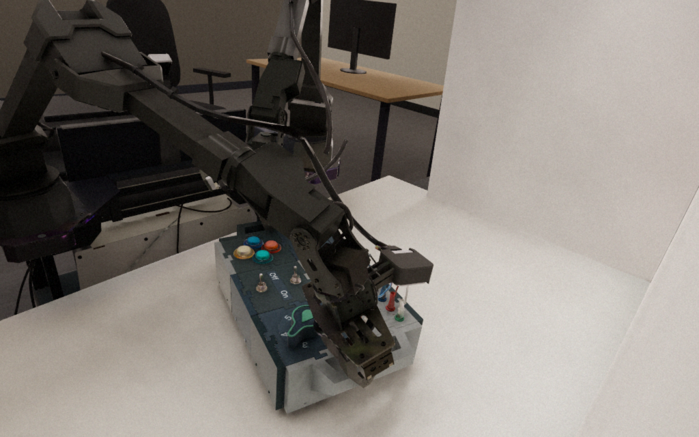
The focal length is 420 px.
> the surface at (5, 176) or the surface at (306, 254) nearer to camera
surface at (306, 254)
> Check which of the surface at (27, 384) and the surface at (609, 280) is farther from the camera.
surface at (609, 280)
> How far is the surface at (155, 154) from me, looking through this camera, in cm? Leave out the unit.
93.6
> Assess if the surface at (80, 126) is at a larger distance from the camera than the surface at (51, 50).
yes
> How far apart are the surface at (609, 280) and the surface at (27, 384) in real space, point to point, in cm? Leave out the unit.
103.9
